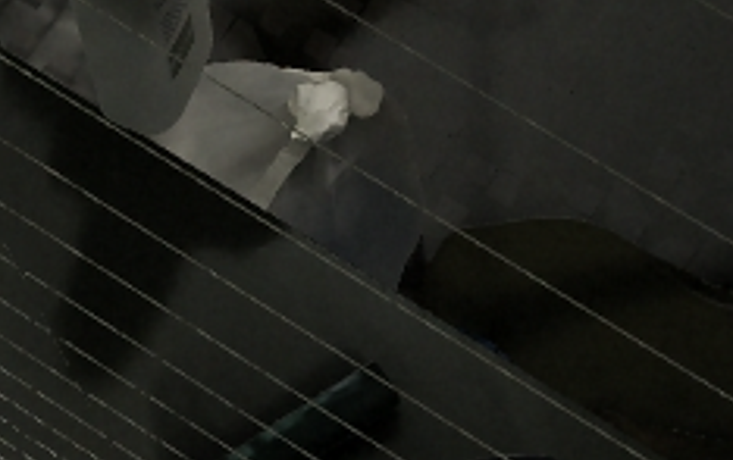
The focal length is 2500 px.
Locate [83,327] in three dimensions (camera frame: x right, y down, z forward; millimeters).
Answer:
(-162, 56, 1429)

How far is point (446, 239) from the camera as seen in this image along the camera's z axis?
7.820ft

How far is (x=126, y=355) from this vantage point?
1422mm

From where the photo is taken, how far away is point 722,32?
8.059ft

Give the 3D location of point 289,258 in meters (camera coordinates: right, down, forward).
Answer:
(-0.044, 0.016, 1.437)

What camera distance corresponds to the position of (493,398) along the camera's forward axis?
1.406 metres

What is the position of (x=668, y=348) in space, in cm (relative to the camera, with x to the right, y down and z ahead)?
(27.7, 10.9, 228.8)

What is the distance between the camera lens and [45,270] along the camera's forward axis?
1440mm

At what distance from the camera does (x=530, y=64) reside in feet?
8.049

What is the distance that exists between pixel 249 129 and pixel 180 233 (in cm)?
74.2

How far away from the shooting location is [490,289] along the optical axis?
2.335 meters

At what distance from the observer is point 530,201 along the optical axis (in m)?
2.408

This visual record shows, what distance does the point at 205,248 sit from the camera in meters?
1.441
